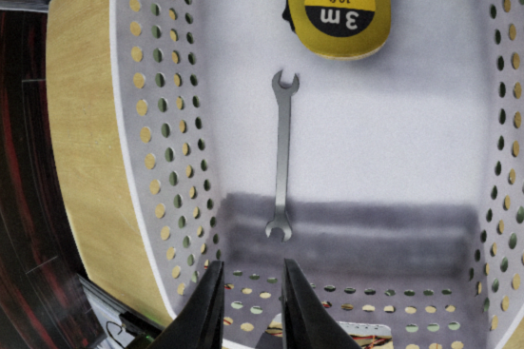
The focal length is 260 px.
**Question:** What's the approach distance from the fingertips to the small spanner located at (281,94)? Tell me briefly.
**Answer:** 0.098 meters or so.

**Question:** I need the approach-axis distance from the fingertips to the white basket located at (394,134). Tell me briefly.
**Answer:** About 0.069 meters, forward only.

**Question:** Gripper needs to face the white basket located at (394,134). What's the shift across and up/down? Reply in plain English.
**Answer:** 0.087 meters to the right and 0.031 meters up, then it's aligned.

